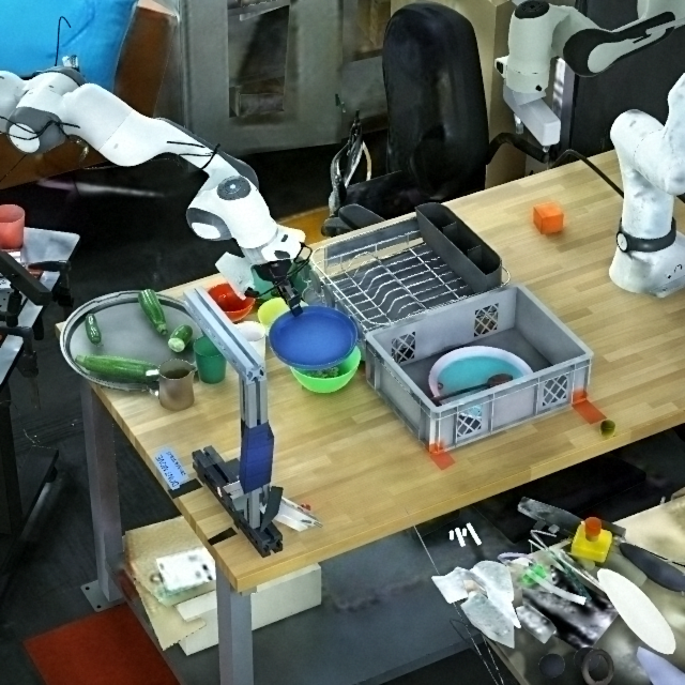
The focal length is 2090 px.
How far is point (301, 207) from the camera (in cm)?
631.2
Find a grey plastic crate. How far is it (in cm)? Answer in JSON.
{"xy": [563, 382], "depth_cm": 436.1}
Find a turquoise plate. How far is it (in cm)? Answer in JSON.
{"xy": [485, 363], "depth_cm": 448.0}
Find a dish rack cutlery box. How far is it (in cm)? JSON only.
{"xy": [438, 233], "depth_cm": 465.1}
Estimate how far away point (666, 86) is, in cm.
500.7
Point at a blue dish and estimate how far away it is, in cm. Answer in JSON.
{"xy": [300, 334], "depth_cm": 433.8}
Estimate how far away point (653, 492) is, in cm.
508.5
